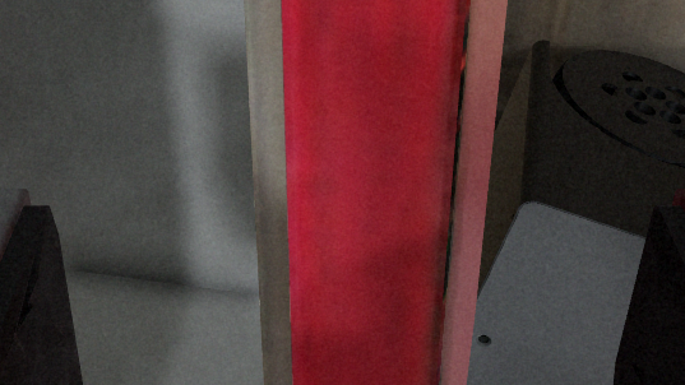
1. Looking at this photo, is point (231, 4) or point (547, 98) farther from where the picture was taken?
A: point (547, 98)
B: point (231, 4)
A
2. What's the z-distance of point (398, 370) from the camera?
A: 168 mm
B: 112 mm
B
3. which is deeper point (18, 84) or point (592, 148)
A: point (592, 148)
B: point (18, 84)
A
